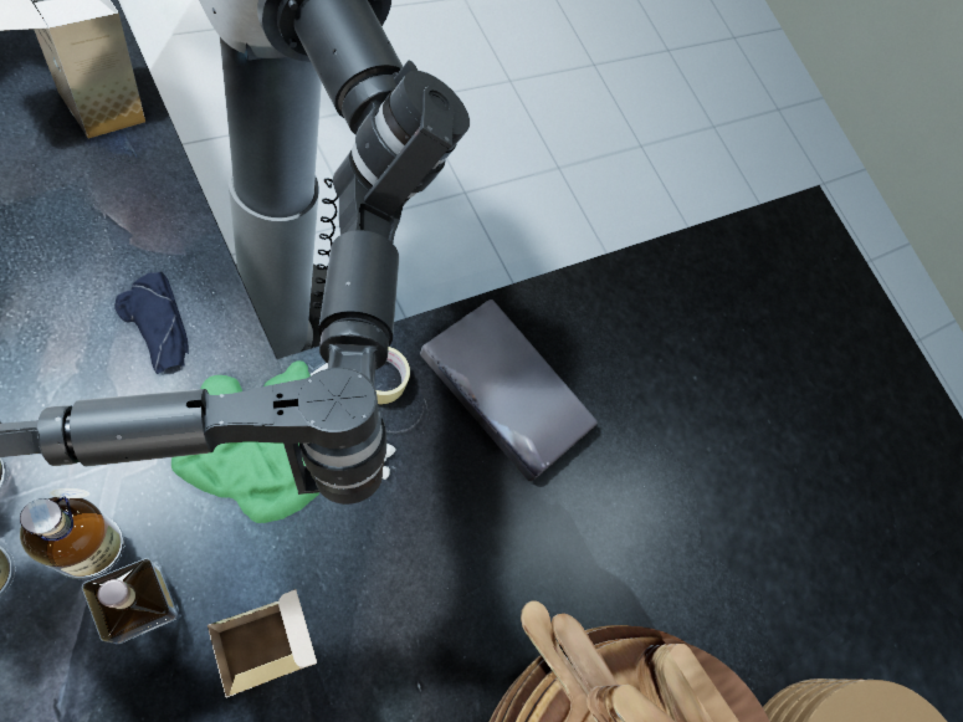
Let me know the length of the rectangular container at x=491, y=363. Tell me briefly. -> 31.4 cm end to end.
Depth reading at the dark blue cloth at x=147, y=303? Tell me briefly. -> 121.7 cm from the camera.
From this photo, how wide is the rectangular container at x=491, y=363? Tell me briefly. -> The rectangular container at x=491, y=363: about 17.8 cm.
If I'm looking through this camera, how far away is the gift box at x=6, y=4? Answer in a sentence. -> Its depth is about 104.6 cm.
